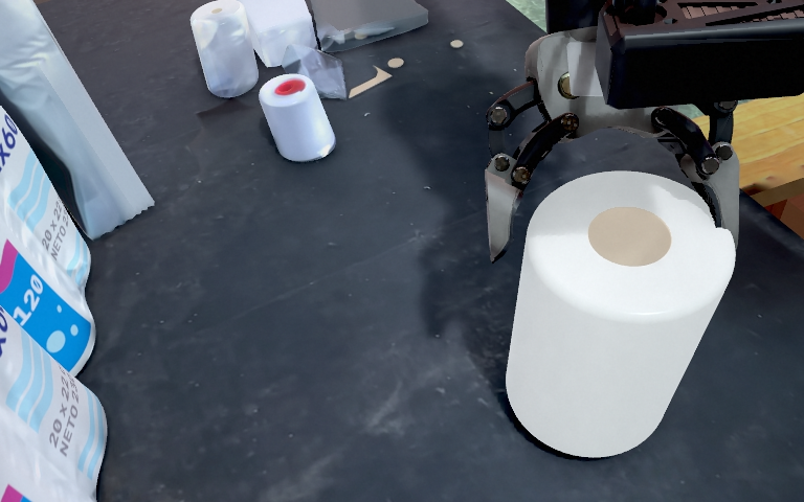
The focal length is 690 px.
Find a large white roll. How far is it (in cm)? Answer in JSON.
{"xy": [611, 349], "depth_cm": 33.0}
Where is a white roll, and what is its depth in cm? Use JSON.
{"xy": [305, 133], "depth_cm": 64.5}
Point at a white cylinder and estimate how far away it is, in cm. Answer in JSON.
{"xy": [239, 62], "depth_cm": 73.9}
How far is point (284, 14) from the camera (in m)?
0.776
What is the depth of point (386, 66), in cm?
76.3
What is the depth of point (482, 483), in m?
0.421
